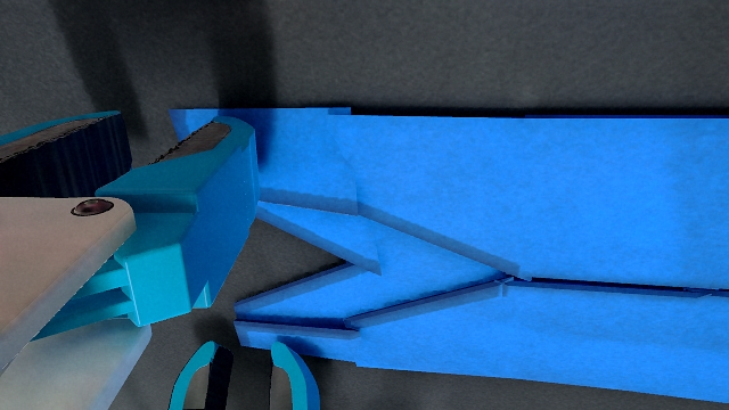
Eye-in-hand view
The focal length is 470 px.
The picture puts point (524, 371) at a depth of 25 cm.
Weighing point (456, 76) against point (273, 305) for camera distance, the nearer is point (456, 76).
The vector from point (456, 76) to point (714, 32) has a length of 8 cm.
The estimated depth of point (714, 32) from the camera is 15 cm.
